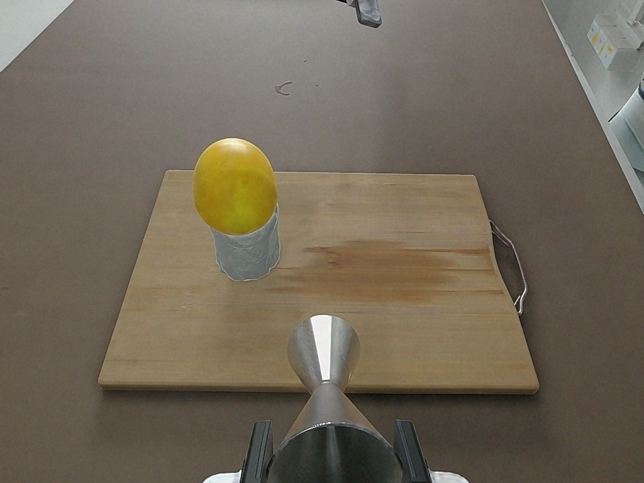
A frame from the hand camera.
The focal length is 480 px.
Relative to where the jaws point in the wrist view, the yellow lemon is 10 centimeters up.
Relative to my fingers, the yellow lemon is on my left.
